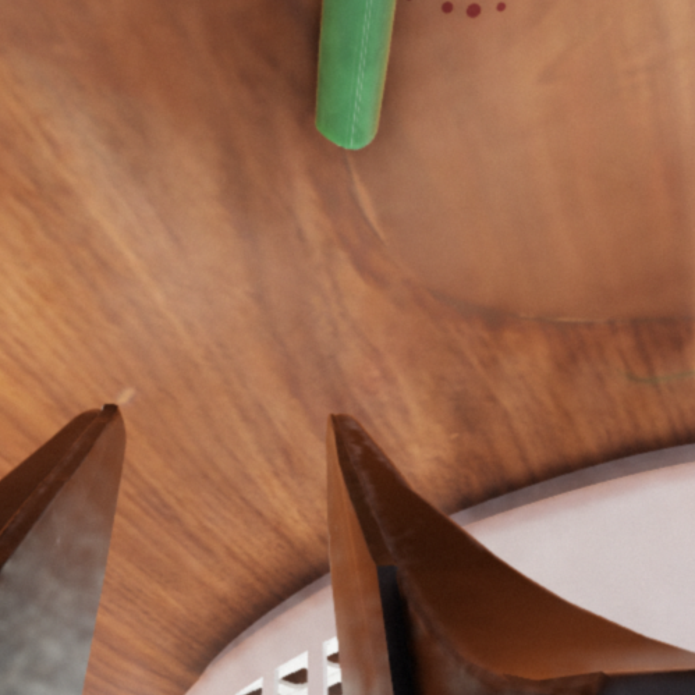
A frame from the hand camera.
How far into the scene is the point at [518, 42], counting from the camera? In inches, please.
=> 5.7 inches.
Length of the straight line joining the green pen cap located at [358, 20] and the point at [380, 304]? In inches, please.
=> 3.1 inches.
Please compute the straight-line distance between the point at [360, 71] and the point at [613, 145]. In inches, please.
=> 2.5 inches.
